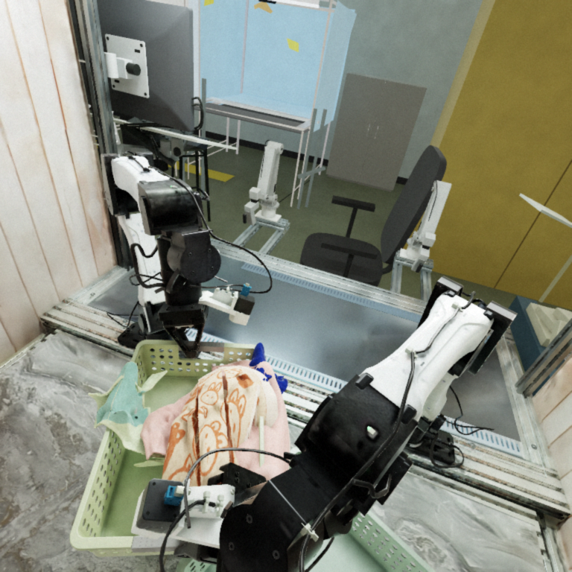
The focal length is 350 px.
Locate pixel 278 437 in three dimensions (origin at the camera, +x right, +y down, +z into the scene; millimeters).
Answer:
(-10, 211, 485)

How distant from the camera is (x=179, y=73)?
2.653 feet

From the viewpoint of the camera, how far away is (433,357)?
34.8 centimetres

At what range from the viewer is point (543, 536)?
677 mm

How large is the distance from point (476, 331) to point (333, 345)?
58.8cm

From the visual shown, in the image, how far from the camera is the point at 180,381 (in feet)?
2.065

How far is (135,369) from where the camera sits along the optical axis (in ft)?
1.755

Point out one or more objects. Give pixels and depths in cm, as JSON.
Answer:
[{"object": "cream towel", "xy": [190, 427], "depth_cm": 44.3}]

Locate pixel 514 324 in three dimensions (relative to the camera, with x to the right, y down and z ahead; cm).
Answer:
(84.2, 14.2, 128.5)

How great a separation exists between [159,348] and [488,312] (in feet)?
1.616

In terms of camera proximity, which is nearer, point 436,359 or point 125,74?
point 436,359

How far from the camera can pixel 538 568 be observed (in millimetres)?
588

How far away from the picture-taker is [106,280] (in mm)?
1037

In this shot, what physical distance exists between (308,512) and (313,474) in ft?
0.145

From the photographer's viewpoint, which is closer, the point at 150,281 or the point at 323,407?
the point at 323,407

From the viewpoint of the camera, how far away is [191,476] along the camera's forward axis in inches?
16.61

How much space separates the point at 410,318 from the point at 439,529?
59.7cm

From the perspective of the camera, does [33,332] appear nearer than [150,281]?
No
